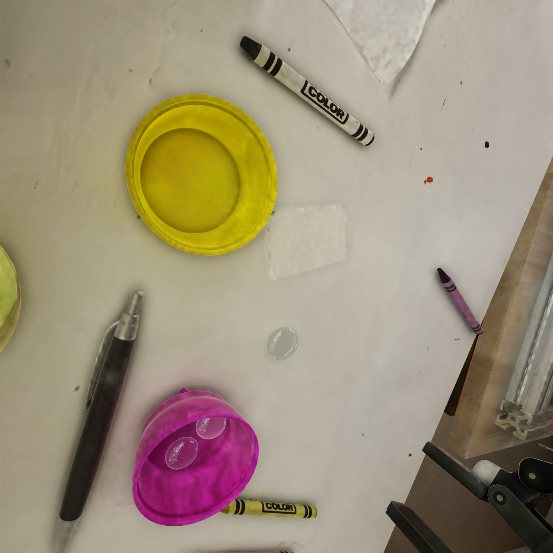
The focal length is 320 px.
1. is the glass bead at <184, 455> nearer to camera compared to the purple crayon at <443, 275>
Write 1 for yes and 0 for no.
1
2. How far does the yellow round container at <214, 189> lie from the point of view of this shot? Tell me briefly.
155 millimeters, roughly.
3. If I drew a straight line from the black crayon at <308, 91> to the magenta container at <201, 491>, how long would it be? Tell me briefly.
About 213 millimeters apart.
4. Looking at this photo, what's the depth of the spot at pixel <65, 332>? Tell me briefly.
The spot at pixel <65, 332> sits about 143 millimeters away.
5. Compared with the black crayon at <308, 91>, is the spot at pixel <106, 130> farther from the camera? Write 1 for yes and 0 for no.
0
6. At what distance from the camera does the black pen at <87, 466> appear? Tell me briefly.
That's 148 millimeters.
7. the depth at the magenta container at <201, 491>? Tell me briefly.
I'd say 168 millimeters.
